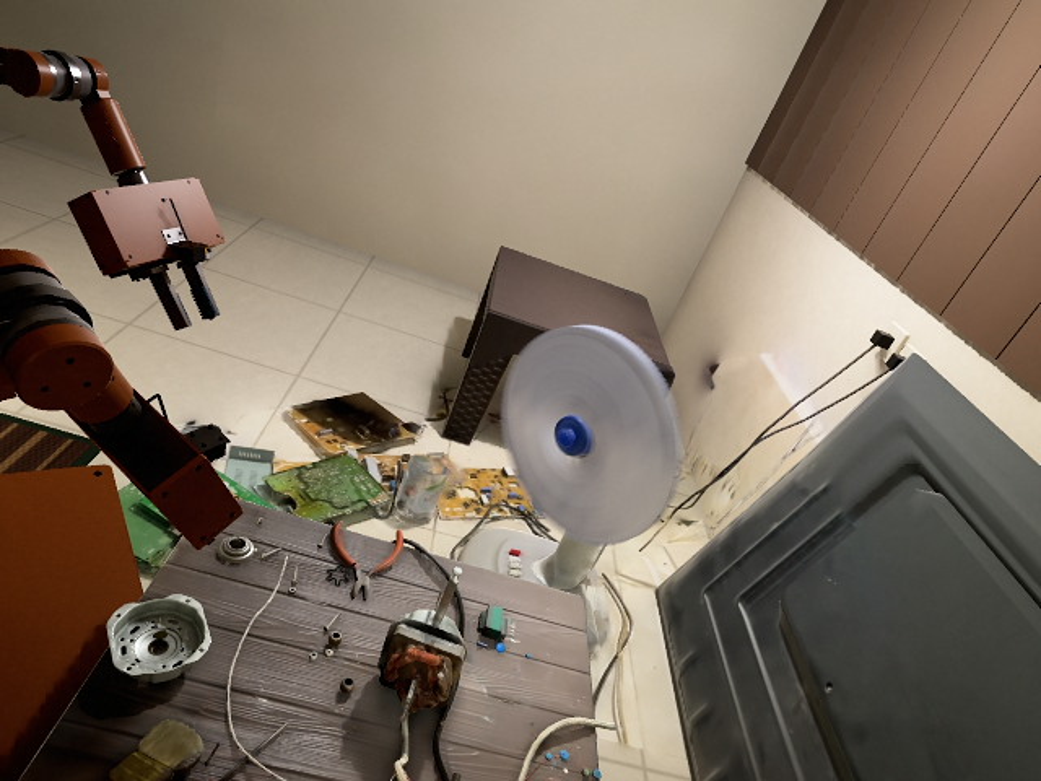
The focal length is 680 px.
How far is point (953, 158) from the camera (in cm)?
144.6
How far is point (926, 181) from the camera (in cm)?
151.3
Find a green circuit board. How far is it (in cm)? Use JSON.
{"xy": [353, 485], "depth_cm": 158.2}
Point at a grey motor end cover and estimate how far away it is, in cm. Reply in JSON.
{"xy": [171, 654], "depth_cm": 70.7}
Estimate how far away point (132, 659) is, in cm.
68.7
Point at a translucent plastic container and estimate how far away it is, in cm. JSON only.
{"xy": [418, 477], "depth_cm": 157.2}
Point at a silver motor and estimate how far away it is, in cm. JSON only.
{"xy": [422, 648], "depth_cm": 72.7}
